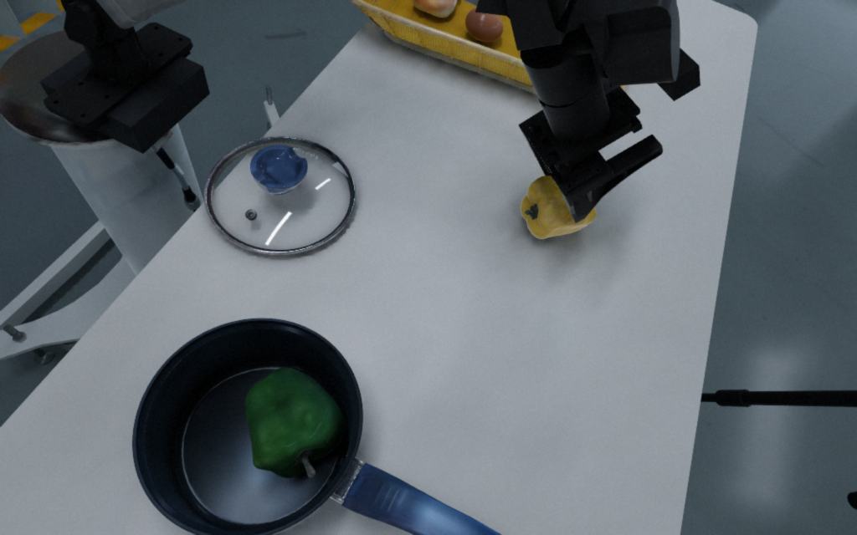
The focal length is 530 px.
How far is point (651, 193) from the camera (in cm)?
72.6
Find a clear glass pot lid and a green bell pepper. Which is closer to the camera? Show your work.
Clear glass pot lid: pixel (305, 196), depth ~ 60.0 cm
Green bell pepper: pixel (284, 445), depth ~ 41.5 cm
Depths: 41.5 < 60.0
Closer: green bell pepper
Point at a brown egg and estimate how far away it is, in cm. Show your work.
Position in the image: (488, 26)
Endpoints: (465, 19), (502, 32)
Span in pixels = sqrt((502 - 465)**2 + (32 - 19)**2) = 39 px
True span ~ 5.9 cm
Distance from the camera = focal length * true span / span in pixels = 530 * 5.9 / 39 = 80.2 cm
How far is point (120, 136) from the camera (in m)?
0.692
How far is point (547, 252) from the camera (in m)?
0.647
